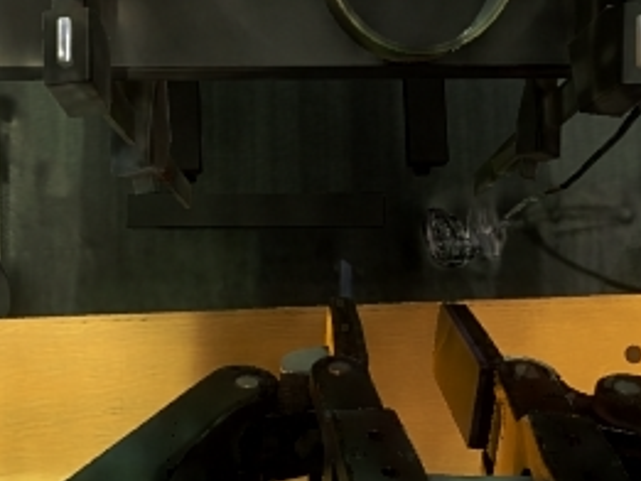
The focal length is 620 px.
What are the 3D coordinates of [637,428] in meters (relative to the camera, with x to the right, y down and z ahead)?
(0.059, 0.035, 0.112)

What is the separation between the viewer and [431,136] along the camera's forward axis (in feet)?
3.503

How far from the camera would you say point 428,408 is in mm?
259

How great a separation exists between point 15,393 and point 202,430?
0.196 m

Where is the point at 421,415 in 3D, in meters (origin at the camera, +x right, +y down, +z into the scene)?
(0.043, 0.076, 0.258)

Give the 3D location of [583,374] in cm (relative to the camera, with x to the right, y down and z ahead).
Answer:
(11.3, 5.8, 26.2)

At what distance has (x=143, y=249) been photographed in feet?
3.716

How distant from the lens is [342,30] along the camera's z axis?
300 mm

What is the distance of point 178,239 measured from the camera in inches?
44.73

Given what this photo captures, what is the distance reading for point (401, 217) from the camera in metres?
1.148

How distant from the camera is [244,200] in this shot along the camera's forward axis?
3.436ft

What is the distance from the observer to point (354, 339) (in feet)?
0.454

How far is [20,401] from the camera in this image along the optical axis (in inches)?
10.12
